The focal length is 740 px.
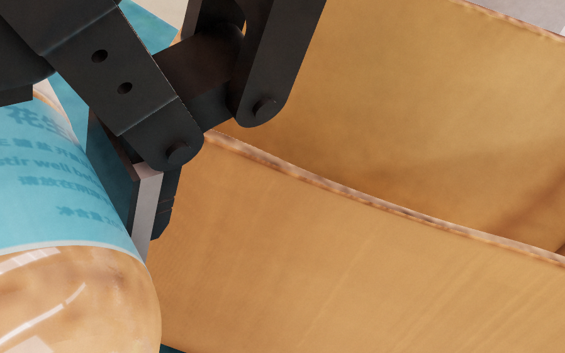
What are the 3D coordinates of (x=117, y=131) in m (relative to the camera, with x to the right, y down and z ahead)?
(-0.027, -0.007, 0.119)

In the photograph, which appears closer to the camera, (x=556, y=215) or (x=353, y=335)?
(x=353, y=335)

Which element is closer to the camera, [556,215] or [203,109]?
[203,109]

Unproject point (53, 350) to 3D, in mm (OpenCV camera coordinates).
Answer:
(-36, 27, 115)

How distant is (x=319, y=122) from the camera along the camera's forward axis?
41.3cm

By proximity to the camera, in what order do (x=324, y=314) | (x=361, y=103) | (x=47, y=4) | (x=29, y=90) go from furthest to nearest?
(x=361, y=103)
(x=324, y=314)
(x=29, y=90)
(x=47, y=4)

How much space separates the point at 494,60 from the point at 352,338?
15.2 cm

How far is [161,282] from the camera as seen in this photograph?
327 millimetres

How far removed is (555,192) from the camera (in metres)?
0.412

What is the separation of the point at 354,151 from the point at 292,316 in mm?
132

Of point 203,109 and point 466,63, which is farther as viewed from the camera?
point 466,63

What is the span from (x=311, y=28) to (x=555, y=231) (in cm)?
34.0

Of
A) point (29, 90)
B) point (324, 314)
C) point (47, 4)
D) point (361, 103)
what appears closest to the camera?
point (47, 4)

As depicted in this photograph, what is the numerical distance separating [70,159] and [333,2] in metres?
0.240

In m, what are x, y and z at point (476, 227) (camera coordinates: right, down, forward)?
(0.115, 0.030, 0.445)

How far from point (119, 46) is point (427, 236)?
0.577 feet

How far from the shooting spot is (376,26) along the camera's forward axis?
36.3cm

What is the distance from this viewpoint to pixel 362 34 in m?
0.368

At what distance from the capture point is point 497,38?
13.97 inches

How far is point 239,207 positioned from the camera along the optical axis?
0.895 ft

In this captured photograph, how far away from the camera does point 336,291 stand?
29.9 centimetres

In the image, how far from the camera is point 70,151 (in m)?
0.145

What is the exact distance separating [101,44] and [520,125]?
1.049 feet
